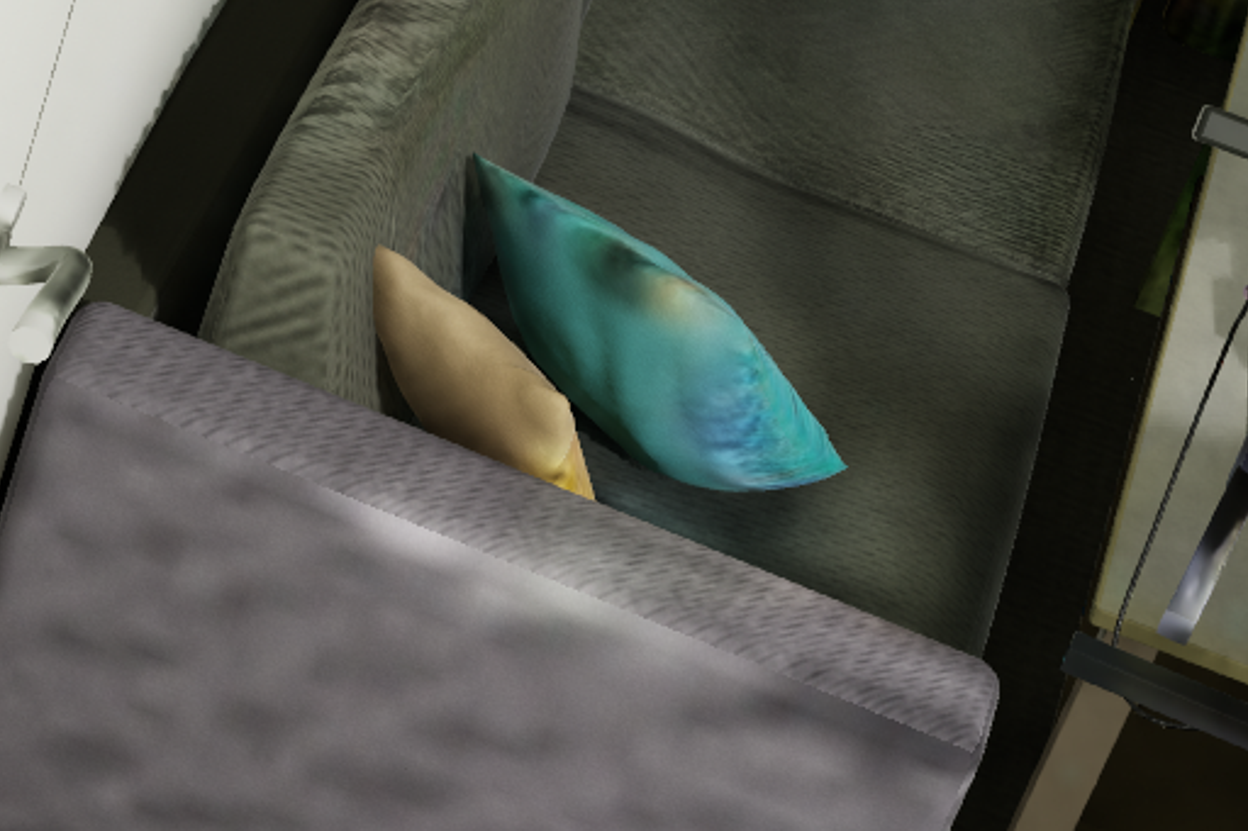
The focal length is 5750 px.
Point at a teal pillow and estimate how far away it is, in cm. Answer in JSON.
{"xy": [625, 354], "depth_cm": 463.4}
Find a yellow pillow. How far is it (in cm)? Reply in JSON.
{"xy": [459, 359], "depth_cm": 443.8}
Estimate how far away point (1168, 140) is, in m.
6.201
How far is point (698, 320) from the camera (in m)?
4.564
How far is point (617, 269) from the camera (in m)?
4.609
